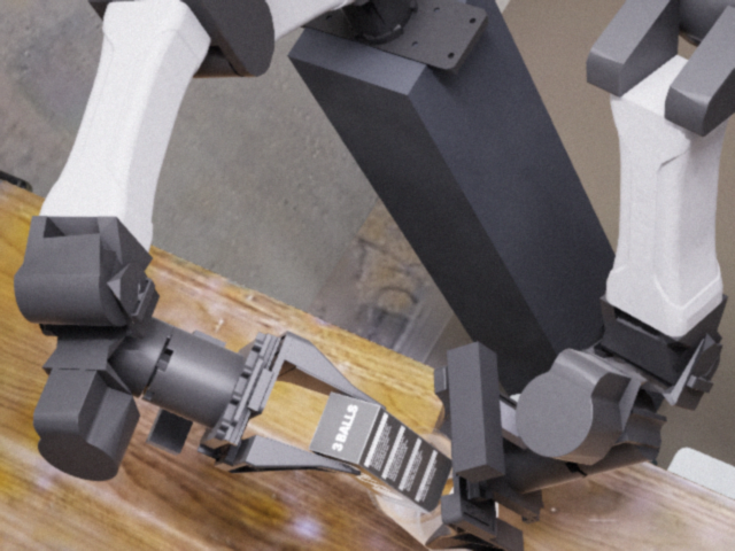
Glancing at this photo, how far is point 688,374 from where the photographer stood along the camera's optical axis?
1259mm

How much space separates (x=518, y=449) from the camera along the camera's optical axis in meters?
1.30

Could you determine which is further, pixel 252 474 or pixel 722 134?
pixel 252 474

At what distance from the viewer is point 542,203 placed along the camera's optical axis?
195.1 cm

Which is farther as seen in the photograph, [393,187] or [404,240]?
[404,240]

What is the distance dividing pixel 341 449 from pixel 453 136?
0.56 meters

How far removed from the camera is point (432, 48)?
168.3cm

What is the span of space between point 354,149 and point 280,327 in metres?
0.33

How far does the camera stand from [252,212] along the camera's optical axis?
2490mm

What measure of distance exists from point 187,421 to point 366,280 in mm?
1285

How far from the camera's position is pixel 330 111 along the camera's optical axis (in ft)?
5.94

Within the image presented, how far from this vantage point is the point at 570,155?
263.8cm

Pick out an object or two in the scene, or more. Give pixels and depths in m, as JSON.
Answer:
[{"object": "golf ball box", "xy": [397, 475], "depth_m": 1.308}]

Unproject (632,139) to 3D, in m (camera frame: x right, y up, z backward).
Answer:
(0.165, 0.085, -1.159)

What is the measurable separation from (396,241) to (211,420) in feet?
4.56

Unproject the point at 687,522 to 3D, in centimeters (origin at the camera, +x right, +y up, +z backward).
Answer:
(23.8, -18.4, -138.0)

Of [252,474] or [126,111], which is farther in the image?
[252,474]

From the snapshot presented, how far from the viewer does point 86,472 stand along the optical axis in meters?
1.26
